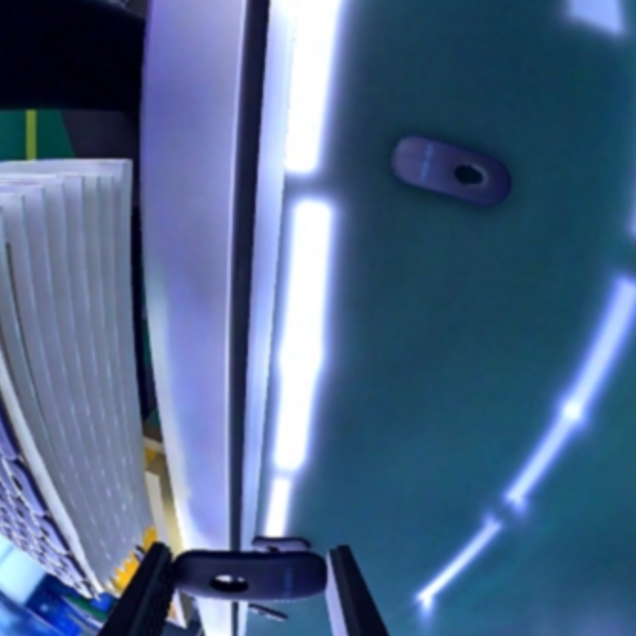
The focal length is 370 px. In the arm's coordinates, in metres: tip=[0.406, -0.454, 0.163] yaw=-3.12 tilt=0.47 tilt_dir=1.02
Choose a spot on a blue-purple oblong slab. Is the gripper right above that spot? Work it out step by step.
Blue-purple oblong slab: pixel (2, 443)
Spot straight below the gripper: (309, 388)
Error right in the image: about -0.140 m
Error up in the image: about 0.003 m
Image right, in the arm's axes = (cos(yaw), sin(yaw)) = (cos(-3.12), sin(-3.12)) = (-1.000, -0.022)
Image up, in the arm's axes = (-sin(yaw), cos(yaw)) = (0.022, -1.000)
Move = error right * image right + error up * image up = -0.140 * (-1.000, -0.022) + 0.003 * (0.022, -1.000) = (0.140, 0.000) m
Target = tip + move = (0.406, -0.454) + (0.140, 0.000) = (0.546, -0.454) m
Length of the move = sqrt(0.140^2 + 0.000^2) = 0.140 m
Lined up (within 0.02 m)? 0.140 >= 0.02, so no
